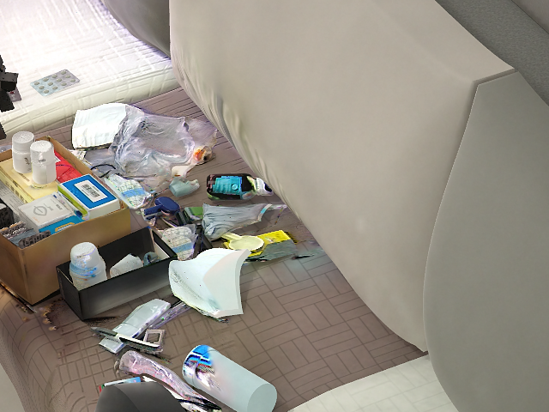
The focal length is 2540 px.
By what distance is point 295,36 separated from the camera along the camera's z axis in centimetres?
386.8

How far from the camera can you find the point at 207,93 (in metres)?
4.166

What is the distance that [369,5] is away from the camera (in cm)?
373.3

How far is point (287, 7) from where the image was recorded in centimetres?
390.3

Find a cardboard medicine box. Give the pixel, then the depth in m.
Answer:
[34, 273], 3.938 m

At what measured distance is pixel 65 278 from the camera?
3.923 m

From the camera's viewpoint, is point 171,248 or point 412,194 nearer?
point 412,194

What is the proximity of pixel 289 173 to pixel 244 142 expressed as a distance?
18.4 centimetres

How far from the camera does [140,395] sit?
92.34 inches

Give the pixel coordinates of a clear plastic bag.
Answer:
[158,139]

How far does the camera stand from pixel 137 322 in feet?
12.734

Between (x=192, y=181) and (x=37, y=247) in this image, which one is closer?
(x=37, y=247)

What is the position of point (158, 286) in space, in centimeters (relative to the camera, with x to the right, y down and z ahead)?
(-18.1, 12.5, 396.2)

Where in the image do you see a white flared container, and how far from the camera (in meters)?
(194, 287), 3.918 meters

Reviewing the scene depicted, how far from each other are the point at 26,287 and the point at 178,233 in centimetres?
27.3

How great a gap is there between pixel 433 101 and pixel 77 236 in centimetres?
69.2

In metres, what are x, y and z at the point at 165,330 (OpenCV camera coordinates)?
(-0.167, 0.190, 3.869)

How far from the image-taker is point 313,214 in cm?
385.7

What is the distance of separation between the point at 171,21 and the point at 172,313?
0.601 metres

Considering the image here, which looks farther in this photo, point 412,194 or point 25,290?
point 25,290
